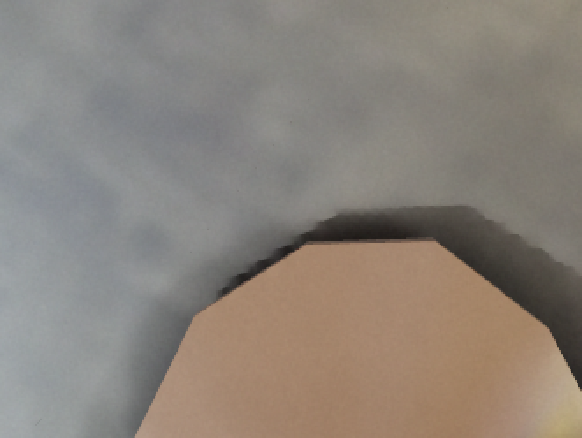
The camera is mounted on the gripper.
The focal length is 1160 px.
* **distance camera to the spot at pixel (382, 152):** 159 millimetres
* **the spot at pixel (206, 90) depth estimate:** 158 millimetres
* **the spot at pixel (132, 236) ↔ the spot at pixel (247, 50) distance:** 31 millimetres
* **estimated depth of the spot at pixel (431, 113):** 158 millimetres
* **the spot at pixel (111, 48) depth:** 157 millimetres
